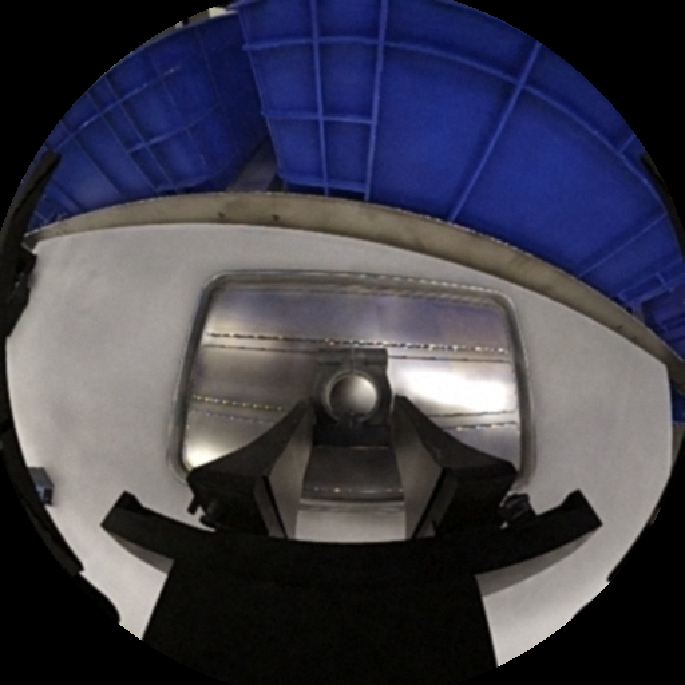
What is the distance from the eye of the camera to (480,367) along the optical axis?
14.8 centimetres

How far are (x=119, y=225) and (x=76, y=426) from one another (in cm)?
25.3

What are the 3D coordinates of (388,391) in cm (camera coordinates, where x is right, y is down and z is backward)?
(2.3, 2.4, -12.0)

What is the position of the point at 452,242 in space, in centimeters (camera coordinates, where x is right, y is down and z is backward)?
(8.6, -7.8, -17.0)

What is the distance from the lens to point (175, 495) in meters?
0.113

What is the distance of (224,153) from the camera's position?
152mm

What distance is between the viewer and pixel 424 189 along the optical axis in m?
0.140

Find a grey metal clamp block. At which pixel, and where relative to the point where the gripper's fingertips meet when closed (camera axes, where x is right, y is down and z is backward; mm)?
[363,363], offset (6, -25, -4)

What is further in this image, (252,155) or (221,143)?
(252,155)

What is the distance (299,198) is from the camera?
0.164 meters

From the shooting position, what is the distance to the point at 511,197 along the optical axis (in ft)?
0.385

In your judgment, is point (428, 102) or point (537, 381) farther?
point (537, 381)

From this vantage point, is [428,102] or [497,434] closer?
[428,102]

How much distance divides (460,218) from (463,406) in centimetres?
13.5

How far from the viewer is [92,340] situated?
0.150 meters

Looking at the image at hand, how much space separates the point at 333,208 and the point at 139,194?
0.733 feet

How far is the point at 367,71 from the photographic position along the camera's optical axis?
0.218ft

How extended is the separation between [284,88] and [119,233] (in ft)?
0.923
